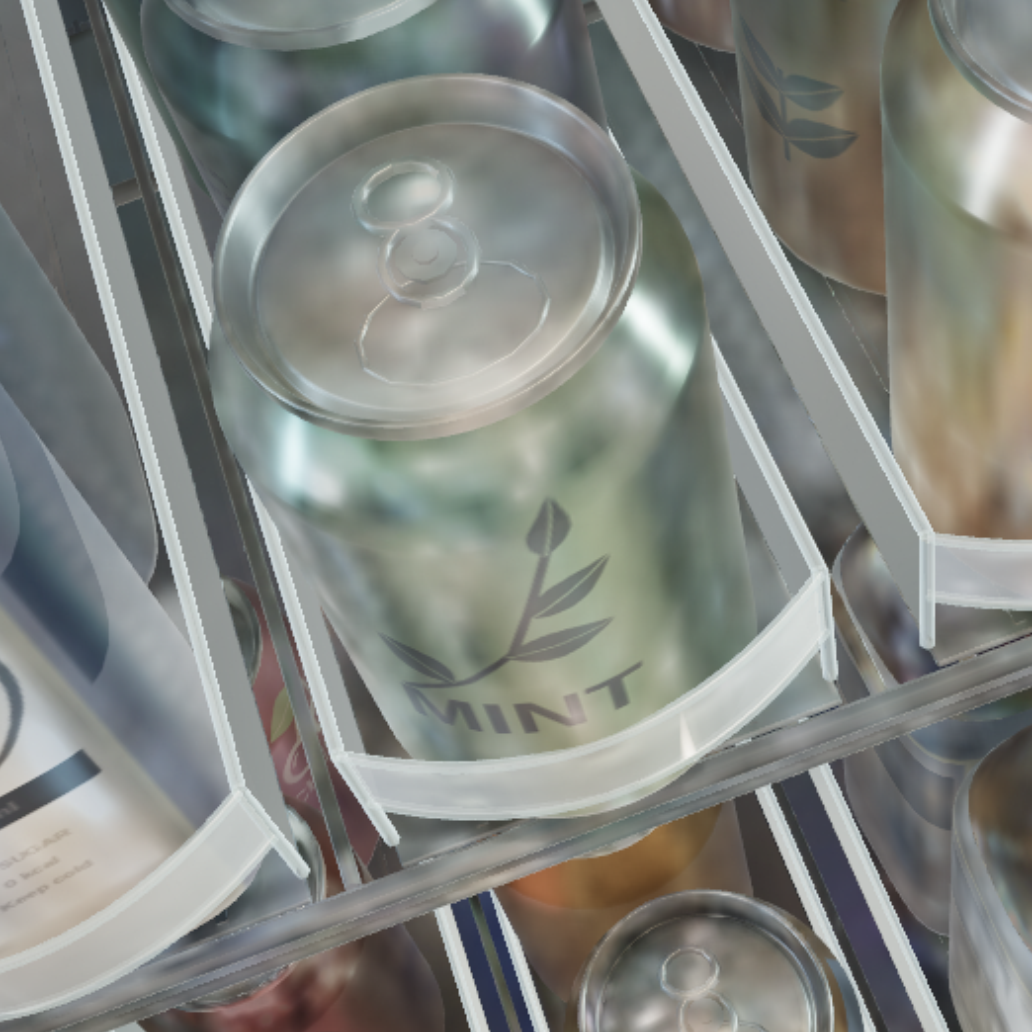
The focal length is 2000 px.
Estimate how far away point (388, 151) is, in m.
0.261
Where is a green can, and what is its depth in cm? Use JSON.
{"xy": [410, 265], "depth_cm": 24.9}
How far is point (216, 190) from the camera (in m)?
0.310
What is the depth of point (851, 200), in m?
0.341
